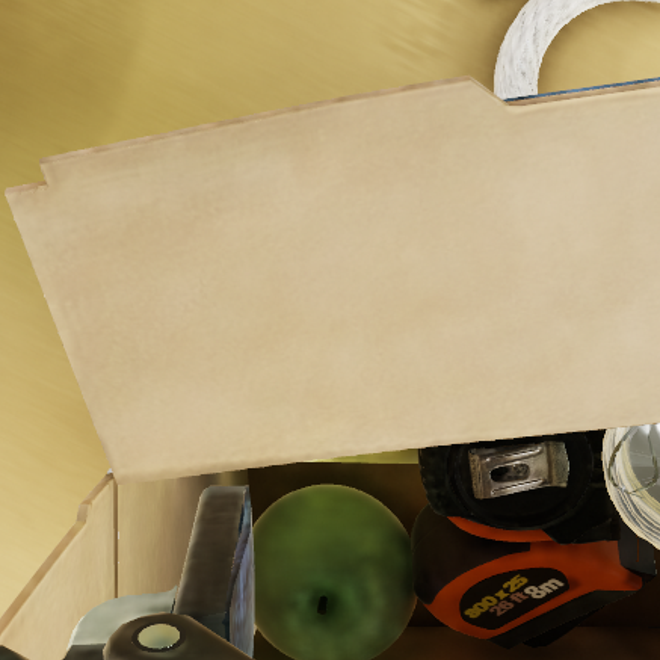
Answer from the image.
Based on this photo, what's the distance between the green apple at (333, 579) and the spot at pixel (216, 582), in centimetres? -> 30.0 cm
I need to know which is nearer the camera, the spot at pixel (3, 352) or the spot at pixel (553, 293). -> the spot at pixel (553, 293)
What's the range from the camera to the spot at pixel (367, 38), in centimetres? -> 44.3 cm
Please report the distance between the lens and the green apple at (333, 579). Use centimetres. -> 41.9 cm
